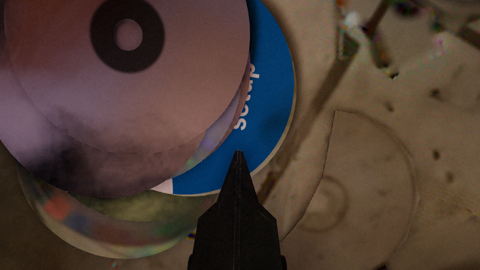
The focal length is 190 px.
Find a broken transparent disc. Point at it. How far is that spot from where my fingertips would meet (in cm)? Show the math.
Where the fingertips would meet: at (239, 149), depth ≈ 9.1 cm
Broken transparent disc: at (370, 199), depth ≈ 11.5 cm
Forward = object depth - fingertip depth = 11.5 - 9.1 = 2.4 cm
Right of the fingertips ≈ 7.9 cm
Down from the fingertips ≈ 3.4 cm
Total distance = √(forward² + right² + down²) = √(2.4² + 7.9² + 3.4²) = 8.9 cm
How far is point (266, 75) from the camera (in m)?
0.100
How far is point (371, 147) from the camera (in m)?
0.111
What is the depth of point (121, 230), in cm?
11.7
